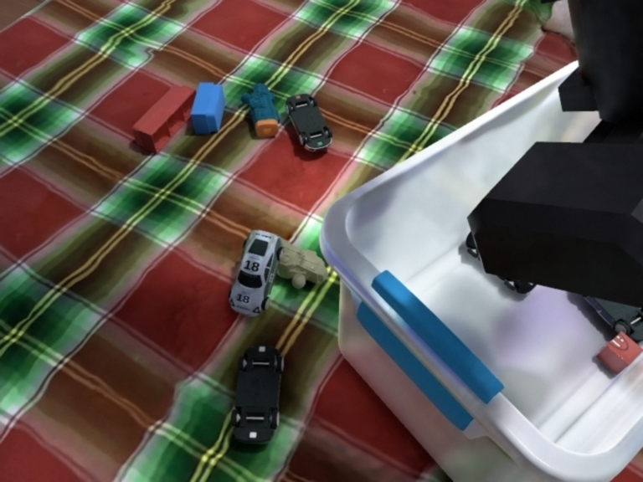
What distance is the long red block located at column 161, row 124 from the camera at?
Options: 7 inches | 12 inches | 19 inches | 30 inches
19 inches
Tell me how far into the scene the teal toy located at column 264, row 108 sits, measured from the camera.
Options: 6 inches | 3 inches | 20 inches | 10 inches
20 inches
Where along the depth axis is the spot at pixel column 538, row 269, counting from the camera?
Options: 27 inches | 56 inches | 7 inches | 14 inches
7 inches
